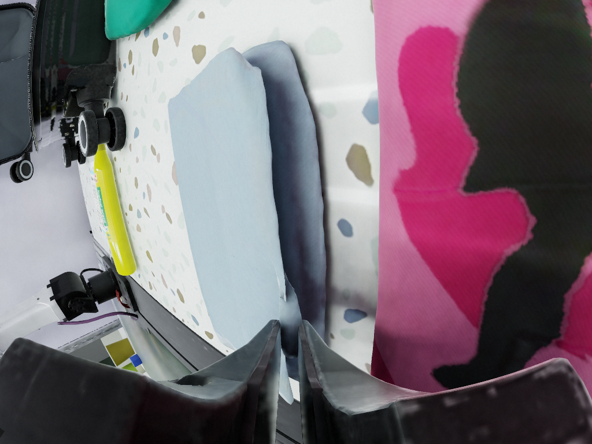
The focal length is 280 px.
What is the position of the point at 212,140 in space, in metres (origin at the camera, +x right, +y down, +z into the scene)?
(-0.045, -0.044, 0.140)

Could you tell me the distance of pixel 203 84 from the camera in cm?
13.5

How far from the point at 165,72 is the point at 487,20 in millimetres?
225

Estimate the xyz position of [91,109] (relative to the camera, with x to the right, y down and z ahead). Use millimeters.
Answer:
(-246, -136, 248)

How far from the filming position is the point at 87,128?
0.731ft

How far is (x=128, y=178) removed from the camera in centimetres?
29.6

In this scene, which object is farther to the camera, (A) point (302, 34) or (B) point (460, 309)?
(A) point (302, 34)

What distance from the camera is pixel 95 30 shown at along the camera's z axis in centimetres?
20.7

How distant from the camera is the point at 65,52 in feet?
0.616

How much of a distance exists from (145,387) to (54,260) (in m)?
0.898

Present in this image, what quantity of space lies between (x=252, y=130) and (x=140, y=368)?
1.125 m

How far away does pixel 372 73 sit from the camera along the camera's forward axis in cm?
9.7

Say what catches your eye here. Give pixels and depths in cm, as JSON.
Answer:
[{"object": "yellow bottle", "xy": [107, 198], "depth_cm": 32.1}, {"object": "blue grey folded cloth", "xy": [228, 163], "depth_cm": 12.8}]

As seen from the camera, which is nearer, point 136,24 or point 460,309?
point 460,309

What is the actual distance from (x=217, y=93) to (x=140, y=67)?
175 millimetres

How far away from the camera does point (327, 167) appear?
12.4 centimetres

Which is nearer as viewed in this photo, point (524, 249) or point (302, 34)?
point (524, 249)

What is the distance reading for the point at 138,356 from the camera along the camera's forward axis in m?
0.763
